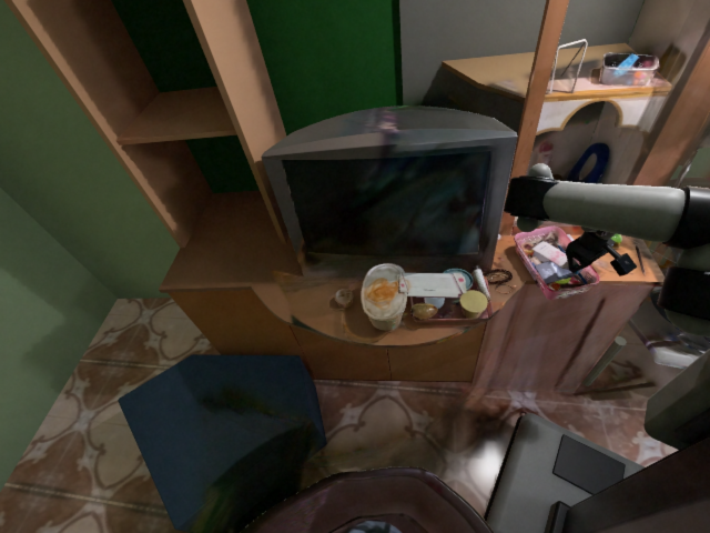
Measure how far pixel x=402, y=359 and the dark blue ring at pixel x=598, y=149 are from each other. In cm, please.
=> I get 104.2 centimeters.
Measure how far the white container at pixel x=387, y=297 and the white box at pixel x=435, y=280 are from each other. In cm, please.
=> I get 14.6 centimeters.
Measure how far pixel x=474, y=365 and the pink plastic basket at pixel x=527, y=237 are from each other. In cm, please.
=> I get 65.2 centimeters.
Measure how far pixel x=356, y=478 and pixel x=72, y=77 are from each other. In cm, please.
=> I get 137.1 centimeters.
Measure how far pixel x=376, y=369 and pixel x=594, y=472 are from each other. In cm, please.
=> I get 85.6 centimeters.
